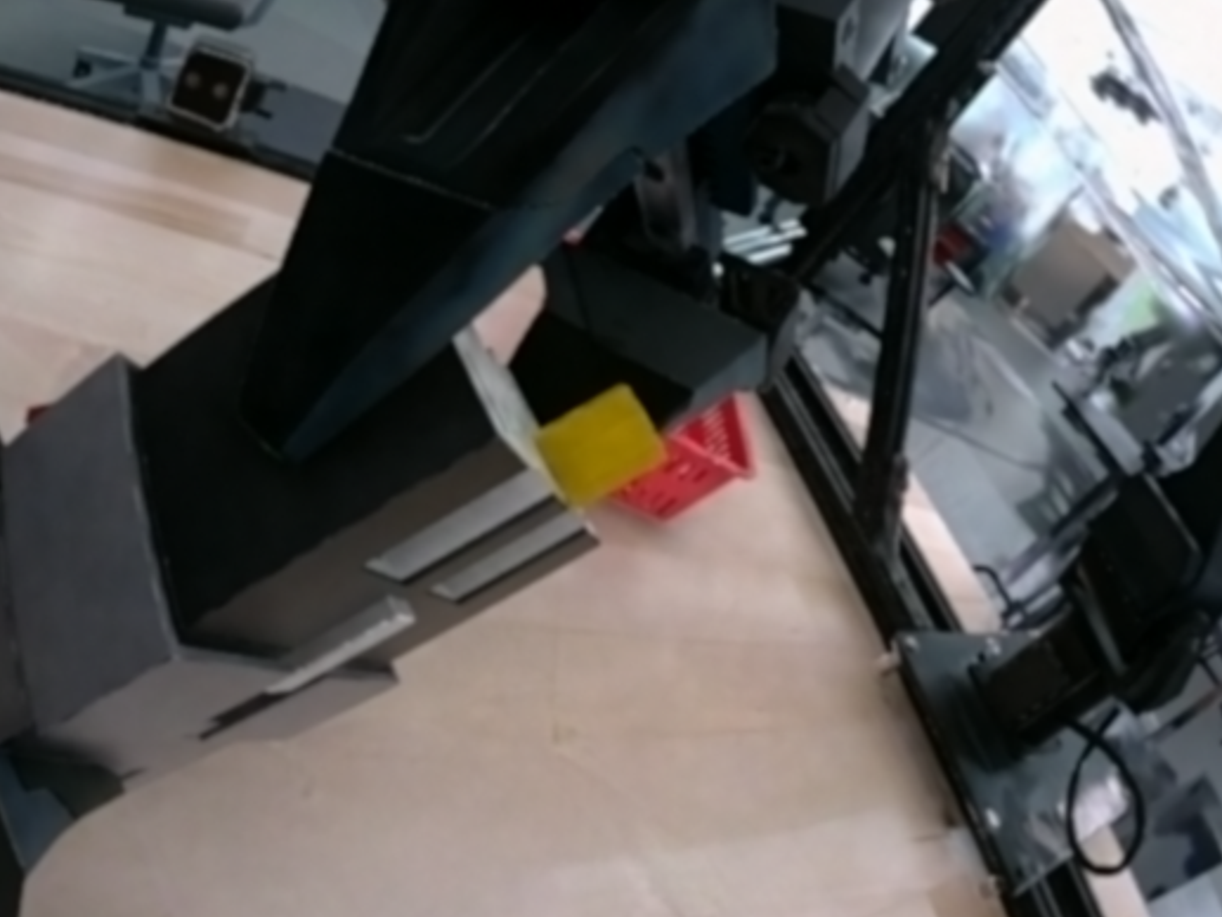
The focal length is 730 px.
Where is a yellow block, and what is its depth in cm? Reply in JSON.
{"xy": [594, 431], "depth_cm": 10.8}
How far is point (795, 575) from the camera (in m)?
0.396
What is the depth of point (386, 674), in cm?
12.3
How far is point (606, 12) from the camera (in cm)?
6.9
